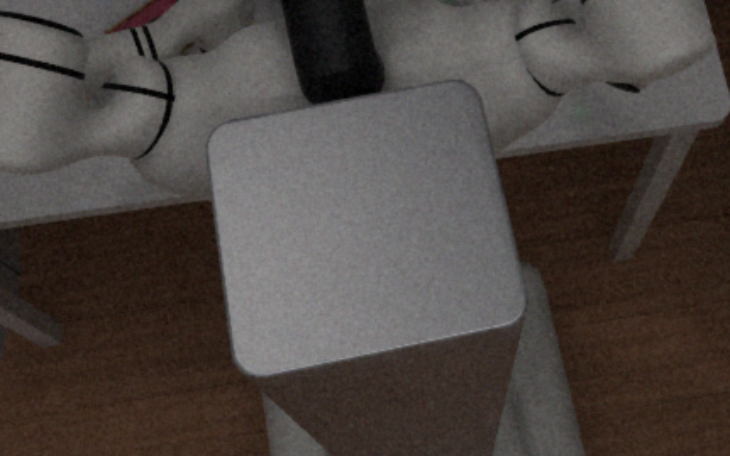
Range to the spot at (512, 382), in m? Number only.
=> 1.66
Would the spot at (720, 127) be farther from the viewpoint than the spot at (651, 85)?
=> yes
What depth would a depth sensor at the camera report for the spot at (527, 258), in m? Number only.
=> 2.05
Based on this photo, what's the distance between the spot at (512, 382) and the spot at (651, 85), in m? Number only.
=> 0.56
